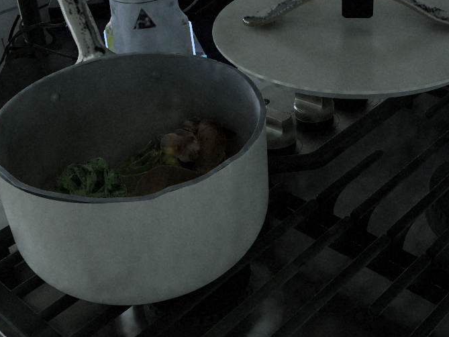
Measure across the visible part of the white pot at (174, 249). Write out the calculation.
Actual size ≈ 21.7 cm
Edges: (10, 100), (254, 240)
Size in the image = √((254 − 10)² + (240 − 100)²) = 281 px
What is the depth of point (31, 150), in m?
0.58
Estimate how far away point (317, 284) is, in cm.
61.4
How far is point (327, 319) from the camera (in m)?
0.58
